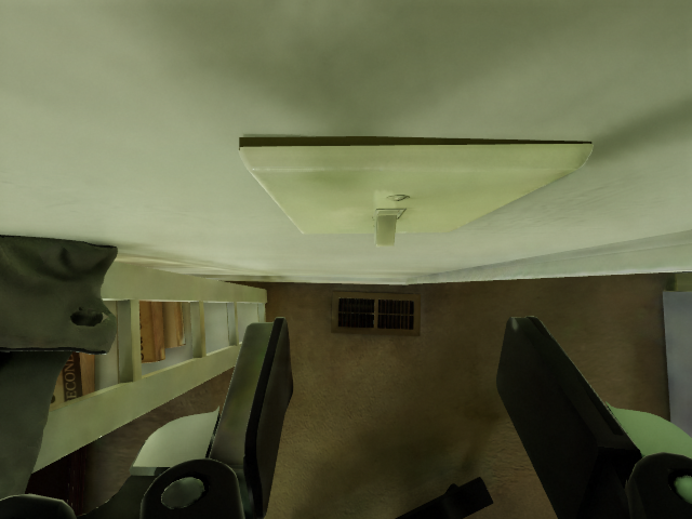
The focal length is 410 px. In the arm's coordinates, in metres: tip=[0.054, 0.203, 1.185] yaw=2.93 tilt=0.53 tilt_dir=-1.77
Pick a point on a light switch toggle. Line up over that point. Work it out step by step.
Light switch toggle: pixel (385, 238)
Where the gripper would land: (354, 292)
Error right in the picture ≈ 0.002 m
Error up in the picture ≈ 0.029 m
Picture right, in the arm's axes = (cos(yaw), sin(yaw)) = (cos(2.93), sin(2.93)) = (-0.978, 0.210)
Picture up, in the arm's axes = (-sin(yaw), cos(yaw)) = (-0.210, -0.978)
Move = error right × picture right + error up × picture up = 0.002 × (-0.978, 0.210) + 0.029 × (-0.210, -0.978) = (-0.008, -0.028) m
Goal = tip + move = (0.054, 0.203) + (-0.008, -0.028) = (0.046, 0.175) m
Length of the move = √((-0.008)² + (-0.028)²) = 0.029 m
Lined up to begin with (within 0.02 m)? 0.029 ≥ 0.02, so no
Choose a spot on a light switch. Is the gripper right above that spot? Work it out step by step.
Light switch: pixel (493, 175)
Where the gripper would land: (354, 292)
Error right in the picture ≈ 0.023 m
Error up in the picture ≈ 0.037 m
Picture right, in the arm's axes = (cos(yaw), sin(yaw)) = (cos(2.93), sin(2.93)) = (-0.978, 0.210)
Picture up, in the arm's axes = (-sin(yaw), cos(yaw)) = (-0.210, -0.978)
Move = error right × picture right + error up × picture up = 0.023 × (-0.978, 0.210) + 0.037 × (-0.210, -0.978) = (-0.030, -0.031) m
Goal = tip + move = (0.054, 0.203) + (-0.030, -0.031) = (0.024, 0.172) m
Length of the move = √((-0.030)² + (-0.031)²) = 0.043 m
Lined up (within 0.02 m)? 0.043 ≥ 0.02, so no
